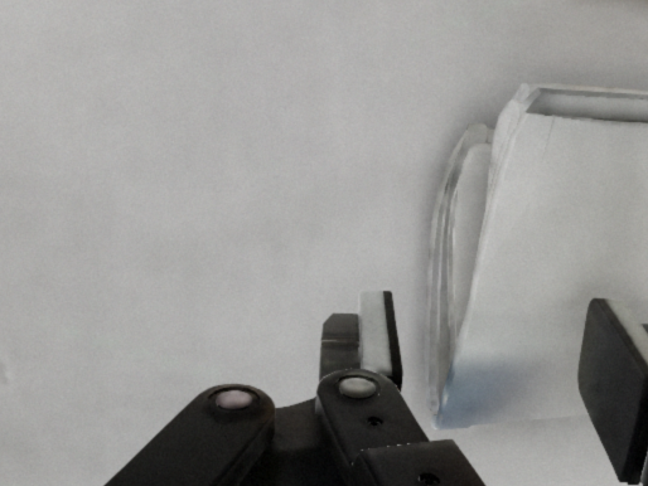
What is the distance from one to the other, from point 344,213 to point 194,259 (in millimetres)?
40

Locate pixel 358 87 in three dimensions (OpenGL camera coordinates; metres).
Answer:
(0.008, 0.037, -0.195)

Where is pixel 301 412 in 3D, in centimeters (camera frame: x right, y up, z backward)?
(-0.3, -2.6, -12.4)

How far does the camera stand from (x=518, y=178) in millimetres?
163

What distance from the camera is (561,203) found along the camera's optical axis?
166mm

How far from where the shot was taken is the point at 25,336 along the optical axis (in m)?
0.215

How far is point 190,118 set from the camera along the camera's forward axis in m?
0.197

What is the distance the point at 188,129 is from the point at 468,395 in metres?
0.094

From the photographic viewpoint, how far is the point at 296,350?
0.218 meters

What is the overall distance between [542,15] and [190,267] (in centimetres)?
10.9

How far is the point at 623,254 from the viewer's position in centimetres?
17.1

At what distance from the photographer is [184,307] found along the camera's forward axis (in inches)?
8.39

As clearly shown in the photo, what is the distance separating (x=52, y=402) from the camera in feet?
0.728

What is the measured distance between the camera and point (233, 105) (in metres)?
0.196

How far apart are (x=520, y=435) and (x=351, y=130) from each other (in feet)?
0.334

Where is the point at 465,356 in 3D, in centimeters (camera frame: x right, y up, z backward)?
(3.2, -2.6, -18.3)
